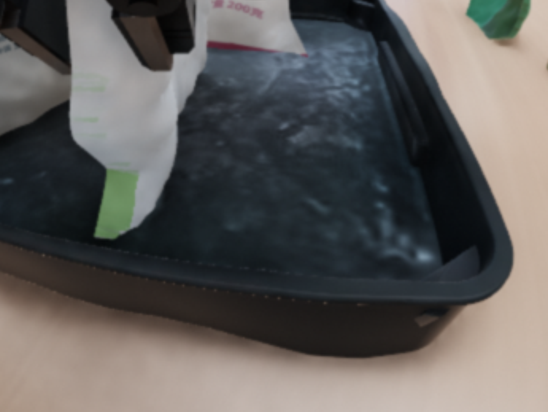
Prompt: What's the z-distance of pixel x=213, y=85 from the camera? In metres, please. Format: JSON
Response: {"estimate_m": 0.204}

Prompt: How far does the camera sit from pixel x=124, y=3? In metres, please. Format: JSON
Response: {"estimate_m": 0.050}

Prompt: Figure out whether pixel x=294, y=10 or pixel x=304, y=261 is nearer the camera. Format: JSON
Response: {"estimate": "pixel x=304, y=261"}

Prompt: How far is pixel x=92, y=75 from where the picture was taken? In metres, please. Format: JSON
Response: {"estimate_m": 0.078}

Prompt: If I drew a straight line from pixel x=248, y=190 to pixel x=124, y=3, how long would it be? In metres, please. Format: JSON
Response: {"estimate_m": 0.099}

